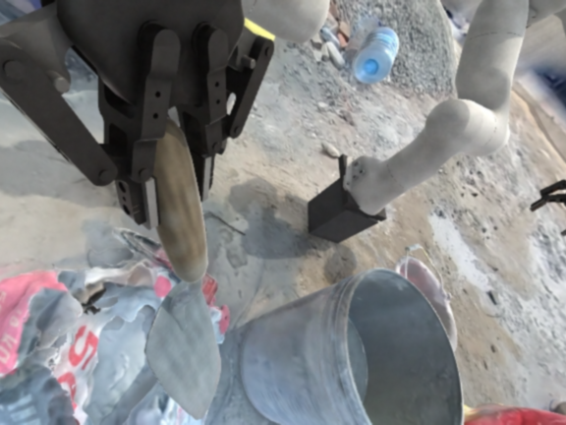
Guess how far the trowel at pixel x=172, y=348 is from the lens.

231 millimetres

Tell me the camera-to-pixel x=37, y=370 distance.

365 millimetres

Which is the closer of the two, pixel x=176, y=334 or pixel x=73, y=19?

Pixel x=73, y=19

